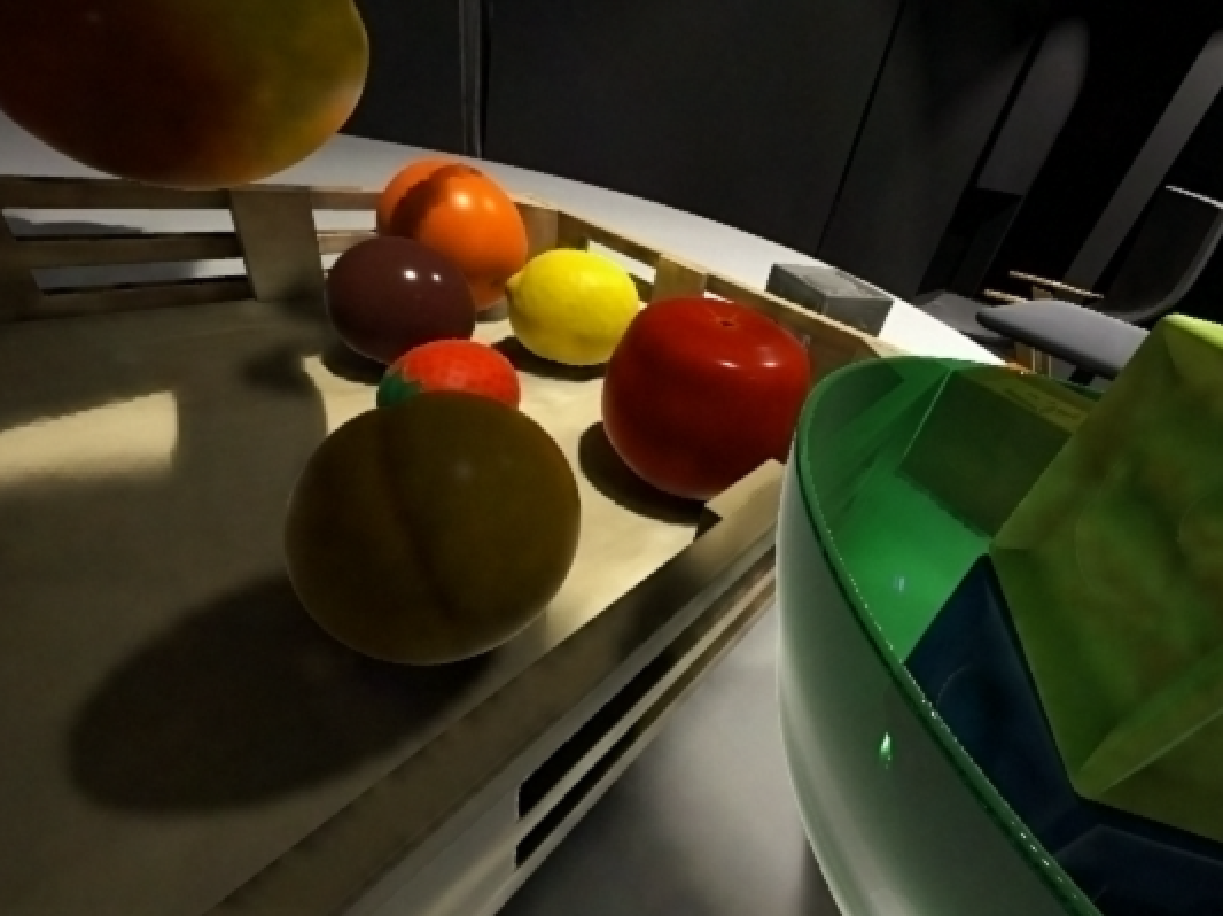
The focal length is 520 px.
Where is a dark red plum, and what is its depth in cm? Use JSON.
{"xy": [388, 274], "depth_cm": 19.2}
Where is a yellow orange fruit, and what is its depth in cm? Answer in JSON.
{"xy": [460, 483], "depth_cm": 9.5}
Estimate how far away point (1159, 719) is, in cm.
6.2
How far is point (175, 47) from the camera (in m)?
0.056
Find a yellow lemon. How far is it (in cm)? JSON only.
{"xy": [588, 292], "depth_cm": 22.7}
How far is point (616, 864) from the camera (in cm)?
10.3
